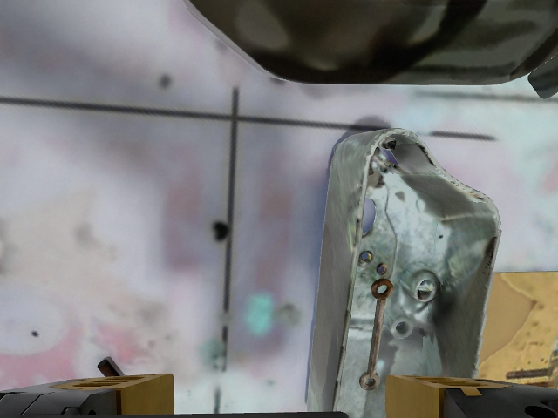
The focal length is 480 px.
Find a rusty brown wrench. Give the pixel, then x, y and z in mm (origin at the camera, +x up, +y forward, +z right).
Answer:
(373, 287), at (-55, 332, 66)

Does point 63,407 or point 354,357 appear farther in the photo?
point 354,357

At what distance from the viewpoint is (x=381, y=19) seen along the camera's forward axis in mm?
238

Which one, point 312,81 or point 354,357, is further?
point 354,357

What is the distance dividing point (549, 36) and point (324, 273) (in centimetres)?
18.5

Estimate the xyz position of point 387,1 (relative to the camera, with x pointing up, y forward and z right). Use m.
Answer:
(0.102, 0.235, 0.053)

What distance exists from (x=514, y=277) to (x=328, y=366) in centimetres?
17.2

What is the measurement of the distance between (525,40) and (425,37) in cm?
5.7

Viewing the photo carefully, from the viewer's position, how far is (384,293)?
33.7cm

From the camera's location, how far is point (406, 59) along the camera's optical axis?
0.249m

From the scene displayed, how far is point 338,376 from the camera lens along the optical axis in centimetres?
28.1

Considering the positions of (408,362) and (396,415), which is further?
(408,362)

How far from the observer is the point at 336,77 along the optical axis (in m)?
0.251

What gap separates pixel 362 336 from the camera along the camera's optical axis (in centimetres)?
35.7

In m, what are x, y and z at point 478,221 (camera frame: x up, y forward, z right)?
(-0.008, 0.293, 0.122)

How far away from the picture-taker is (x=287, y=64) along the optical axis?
24.4 cm

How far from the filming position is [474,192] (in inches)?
10.51

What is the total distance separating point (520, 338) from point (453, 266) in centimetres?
12.4
